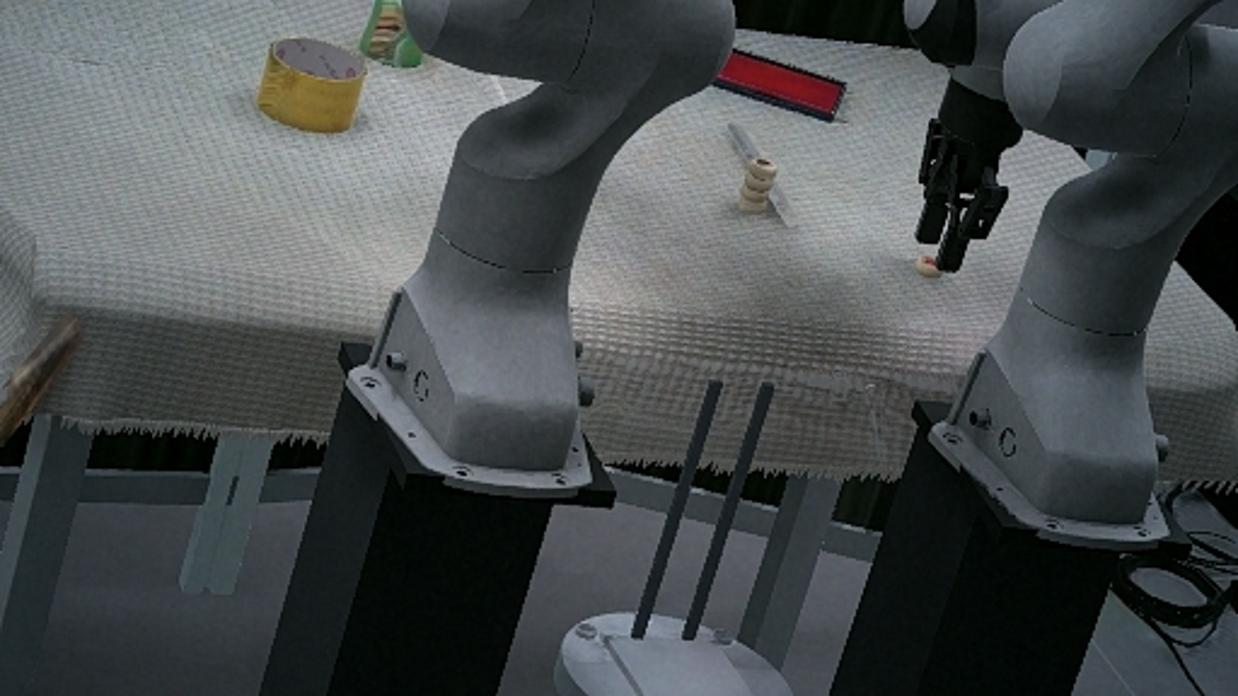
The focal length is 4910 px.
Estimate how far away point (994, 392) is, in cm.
394.6
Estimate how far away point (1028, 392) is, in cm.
391.4
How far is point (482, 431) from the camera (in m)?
3.695
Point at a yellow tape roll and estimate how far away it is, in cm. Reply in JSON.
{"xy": [305, 76], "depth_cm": 419.3}
